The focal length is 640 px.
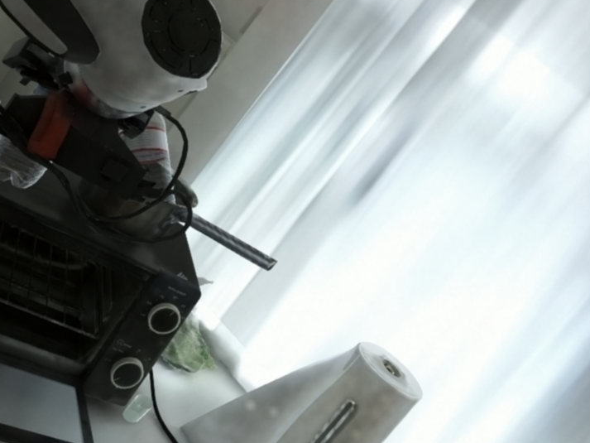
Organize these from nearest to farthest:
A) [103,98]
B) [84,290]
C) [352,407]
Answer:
[103,98] → [352,407] → [84,290]

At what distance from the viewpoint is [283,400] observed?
92.9 cm

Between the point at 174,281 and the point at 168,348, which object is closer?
the point at 174,281

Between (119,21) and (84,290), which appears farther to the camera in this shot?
(84,290)

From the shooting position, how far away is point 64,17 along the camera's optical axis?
0.489 metres

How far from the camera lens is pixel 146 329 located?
893 millimetres

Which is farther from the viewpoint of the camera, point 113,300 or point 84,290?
point 84,290

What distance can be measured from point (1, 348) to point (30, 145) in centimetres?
35.8

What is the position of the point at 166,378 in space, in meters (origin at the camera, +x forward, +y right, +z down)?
(1.069, -0.203, 0.253)

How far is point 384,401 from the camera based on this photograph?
84.0cm

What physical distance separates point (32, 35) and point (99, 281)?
547mm

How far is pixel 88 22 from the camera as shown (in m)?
0.494

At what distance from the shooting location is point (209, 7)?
502 millimetres

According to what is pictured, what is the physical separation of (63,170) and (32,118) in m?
0.356

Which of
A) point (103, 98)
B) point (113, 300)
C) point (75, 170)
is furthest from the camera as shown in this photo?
point (113, 300)

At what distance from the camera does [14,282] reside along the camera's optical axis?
982 mm

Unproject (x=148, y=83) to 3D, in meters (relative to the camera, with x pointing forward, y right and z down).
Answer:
(0.508, -0.112, -0.107)

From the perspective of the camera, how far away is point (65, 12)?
0.487 m

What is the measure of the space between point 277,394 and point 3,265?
0.445 metres

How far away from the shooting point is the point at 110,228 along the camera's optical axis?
0.877 metres

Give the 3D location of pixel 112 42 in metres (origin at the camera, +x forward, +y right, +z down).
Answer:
(0.494, -0.136, -0.135)

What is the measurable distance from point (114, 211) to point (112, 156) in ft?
0.781

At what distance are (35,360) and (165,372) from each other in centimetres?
25.7
